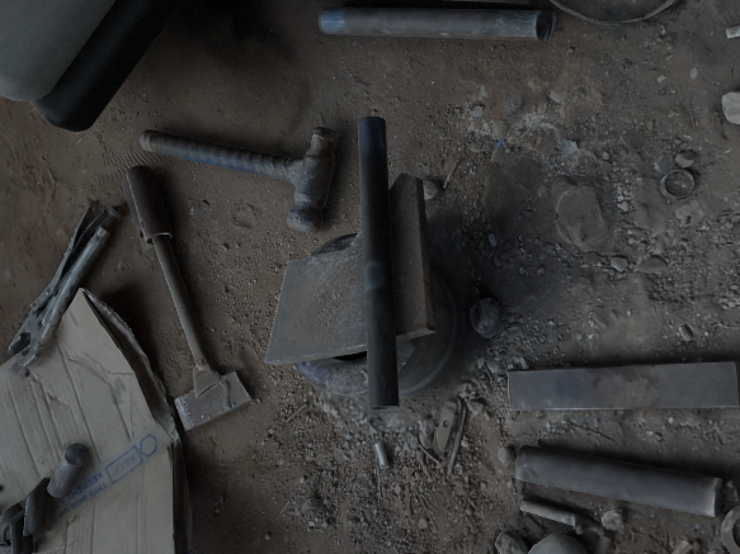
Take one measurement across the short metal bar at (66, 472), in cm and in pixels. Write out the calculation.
True size ≈ 6.8 cm
Edges: (55, 496), (82, 443)
Apparent size = √((82 − 55)² + (496 − 443)²) = 59 px
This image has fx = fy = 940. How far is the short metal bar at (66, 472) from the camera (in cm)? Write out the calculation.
Depth = focal length × true size / apparent size = 940 × 6.8 / 59 = 108.3 cm
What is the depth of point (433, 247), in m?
1.000
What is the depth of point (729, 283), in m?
0.874
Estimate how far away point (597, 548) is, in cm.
86.9
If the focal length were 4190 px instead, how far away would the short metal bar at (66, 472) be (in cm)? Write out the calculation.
Depth = focal length × true size / apparent size = 4190 × 6.8 / 59 = 482.9 cm
